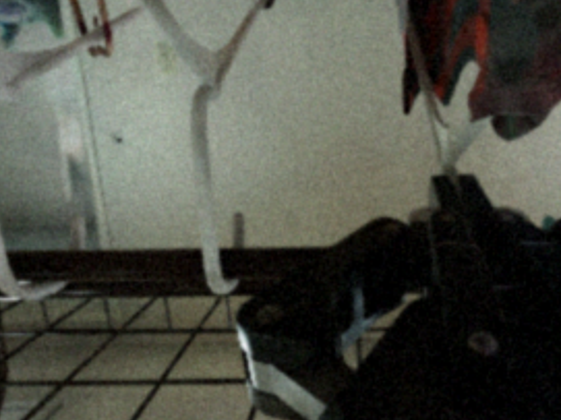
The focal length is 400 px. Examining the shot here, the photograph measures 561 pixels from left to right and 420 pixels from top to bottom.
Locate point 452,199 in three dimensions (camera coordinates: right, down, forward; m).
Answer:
(0.063, -0.004, 0.134)

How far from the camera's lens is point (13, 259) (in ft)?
0.78

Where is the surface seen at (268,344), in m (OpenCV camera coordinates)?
(-0.001, 0.028, 0.087)

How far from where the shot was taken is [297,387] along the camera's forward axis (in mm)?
84

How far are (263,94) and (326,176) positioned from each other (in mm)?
477

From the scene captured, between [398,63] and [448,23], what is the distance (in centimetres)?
169.1

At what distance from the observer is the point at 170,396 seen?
1895 mm

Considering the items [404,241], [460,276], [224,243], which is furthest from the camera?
[224,243]

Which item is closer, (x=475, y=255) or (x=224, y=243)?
(x=475, y=255)

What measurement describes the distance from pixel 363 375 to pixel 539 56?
2.62 inches

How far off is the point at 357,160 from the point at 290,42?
2.000ft

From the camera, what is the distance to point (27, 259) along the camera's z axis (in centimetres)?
23.7

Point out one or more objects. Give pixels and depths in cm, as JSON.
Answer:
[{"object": "clothes rack", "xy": [116, 276], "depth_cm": 22.7}]

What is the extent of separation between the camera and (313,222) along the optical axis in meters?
2.00

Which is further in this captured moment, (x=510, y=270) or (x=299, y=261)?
(x=299, y=261)

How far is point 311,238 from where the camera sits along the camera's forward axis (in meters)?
2.02

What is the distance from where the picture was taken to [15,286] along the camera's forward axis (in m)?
0.22

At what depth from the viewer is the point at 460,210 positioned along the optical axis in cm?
12.6
